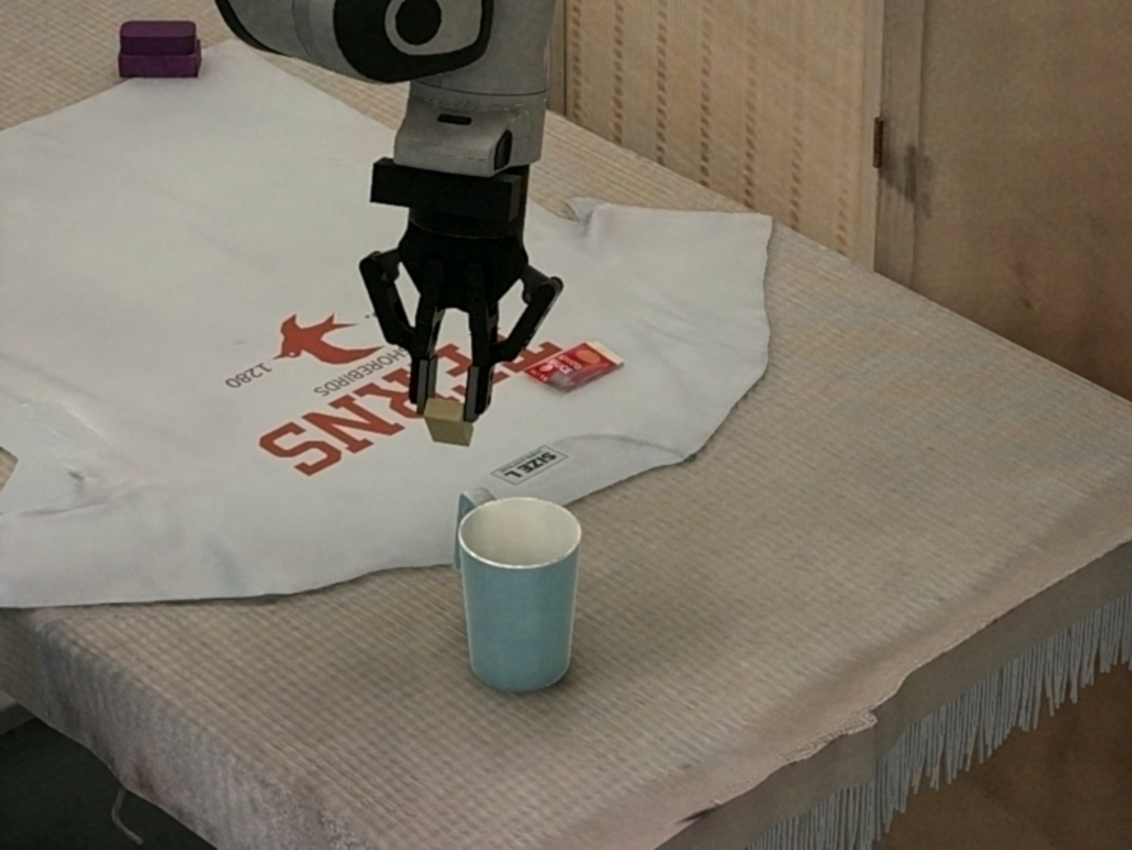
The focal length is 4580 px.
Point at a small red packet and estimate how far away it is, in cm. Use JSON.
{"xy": [595, 358], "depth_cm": 327.8}
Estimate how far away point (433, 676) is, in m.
2.968
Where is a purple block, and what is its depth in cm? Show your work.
Location: (183, 57)
Opposite edges: (119, 49), (200, 49)
Size in pixels = 200 - 119 = 81 px
Actual size: about 6.4 cm
Distance = focal length * actual size / size in pixels = 4580 * 6.4 / 81 = 361.9 cm
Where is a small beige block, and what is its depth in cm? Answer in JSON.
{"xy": [457, 431], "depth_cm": 296.2}
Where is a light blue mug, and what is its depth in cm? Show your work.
Location: (544, 538)
Opposite edges: (503, 689), (522, 497)
Size in pixels = sqrt((522 - 503)^2 + (689 - 497)^2) = 193 px
Actual size: about 12.4 cm
Distance = focal length * actual size / size in pixels = 4580 * 12.4 / 193 = 294.3 cm
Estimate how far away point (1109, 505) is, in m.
3.145
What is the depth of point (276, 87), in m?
3.621
